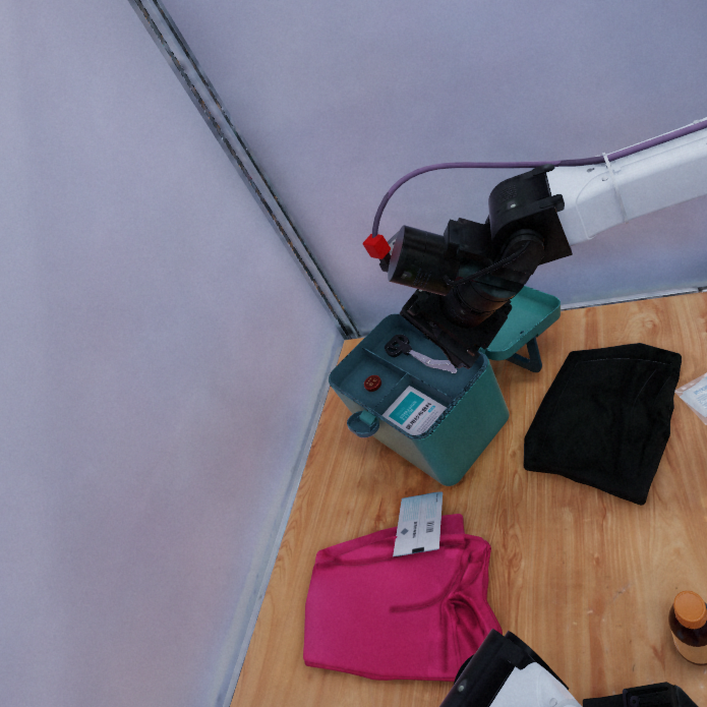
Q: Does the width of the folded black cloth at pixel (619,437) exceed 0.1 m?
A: yes
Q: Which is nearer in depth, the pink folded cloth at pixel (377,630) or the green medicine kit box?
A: pink folded cloth
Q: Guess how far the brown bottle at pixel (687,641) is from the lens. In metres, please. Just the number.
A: 0.604
